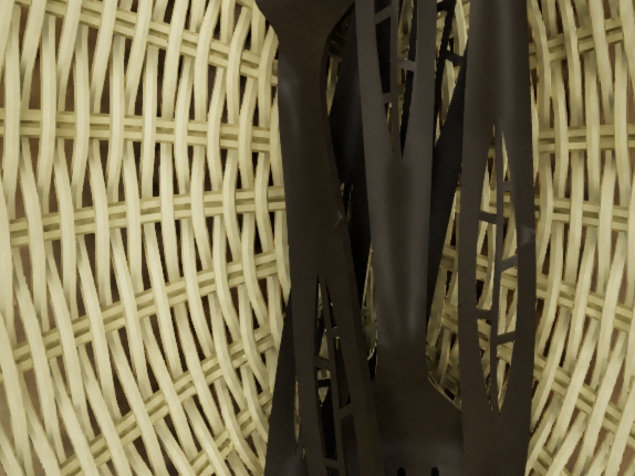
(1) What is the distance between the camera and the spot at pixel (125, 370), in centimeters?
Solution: 16.5
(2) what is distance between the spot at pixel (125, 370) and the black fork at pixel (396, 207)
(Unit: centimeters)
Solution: 5.9
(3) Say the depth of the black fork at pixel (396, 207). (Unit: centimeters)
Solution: 14.5
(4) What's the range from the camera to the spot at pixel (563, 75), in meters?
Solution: 0.164
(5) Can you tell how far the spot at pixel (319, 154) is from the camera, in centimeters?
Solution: 14.4
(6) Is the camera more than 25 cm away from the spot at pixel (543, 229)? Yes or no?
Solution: no
